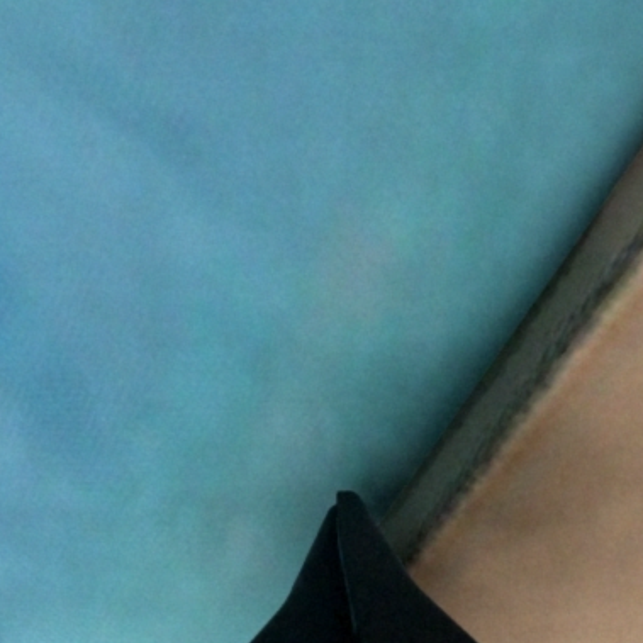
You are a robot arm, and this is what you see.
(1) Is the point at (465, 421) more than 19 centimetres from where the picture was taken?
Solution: nope
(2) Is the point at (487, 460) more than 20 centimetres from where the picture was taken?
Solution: nope
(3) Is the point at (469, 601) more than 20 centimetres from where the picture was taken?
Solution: nope
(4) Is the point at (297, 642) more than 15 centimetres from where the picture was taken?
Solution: nope
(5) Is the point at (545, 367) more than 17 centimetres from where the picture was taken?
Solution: nope
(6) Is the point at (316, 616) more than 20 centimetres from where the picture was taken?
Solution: nope
